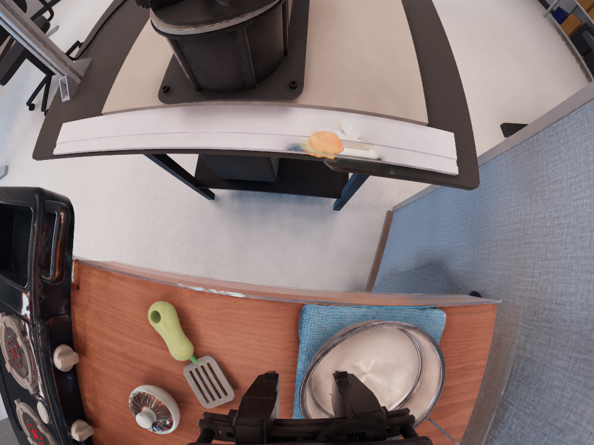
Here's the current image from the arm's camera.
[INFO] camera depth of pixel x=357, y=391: 0.10 metres
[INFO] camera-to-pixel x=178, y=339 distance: 0.15 metres
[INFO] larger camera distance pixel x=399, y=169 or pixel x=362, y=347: pixel x=399, y=169
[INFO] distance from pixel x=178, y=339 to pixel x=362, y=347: 0.13 metres
